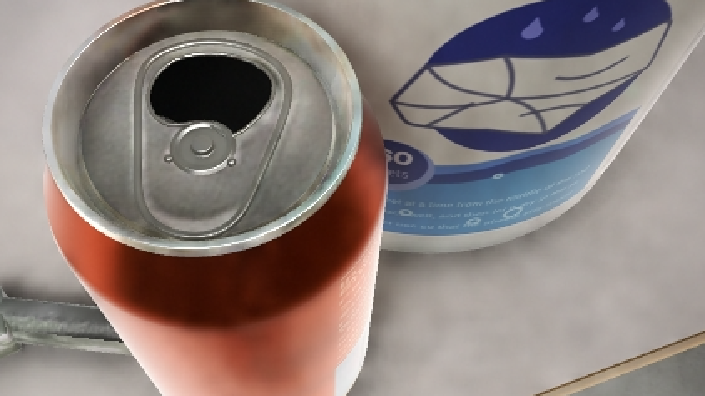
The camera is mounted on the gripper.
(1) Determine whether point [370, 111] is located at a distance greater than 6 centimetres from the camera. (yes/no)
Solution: Yes.
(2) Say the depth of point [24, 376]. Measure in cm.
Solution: 22 centimetres.
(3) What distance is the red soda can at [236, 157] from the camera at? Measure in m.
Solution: 0.13 metres.
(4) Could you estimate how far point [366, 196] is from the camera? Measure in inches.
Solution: 5 inches.
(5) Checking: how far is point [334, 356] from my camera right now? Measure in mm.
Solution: 170 millimetres.
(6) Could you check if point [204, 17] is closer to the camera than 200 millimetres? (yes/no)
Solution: Yes.
